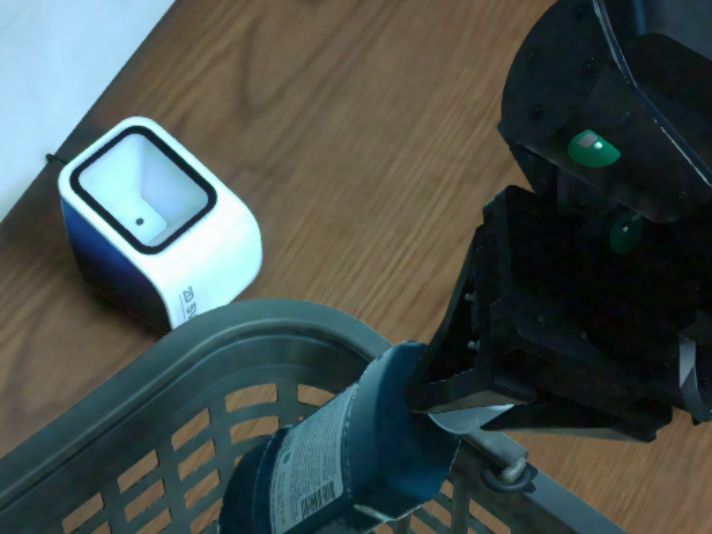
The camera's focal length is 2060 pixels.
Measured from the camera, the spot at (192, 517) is 1.04 m away.
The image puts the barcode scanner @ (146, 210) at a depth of 1.37 m.
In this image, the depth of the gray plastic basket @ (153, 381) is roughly 0.97 m.
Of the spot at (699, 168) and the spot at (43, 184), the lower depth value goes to the spot at (699, 168).
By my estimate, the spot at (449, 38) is 1.55 m from the camera.
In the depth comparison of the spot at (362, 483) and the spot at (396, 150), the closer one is the spot at (362, 483).
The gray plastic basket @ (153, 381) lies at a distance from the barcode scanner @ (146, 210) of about 0.42 m.
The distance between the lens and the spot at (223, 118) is 1.49 m.
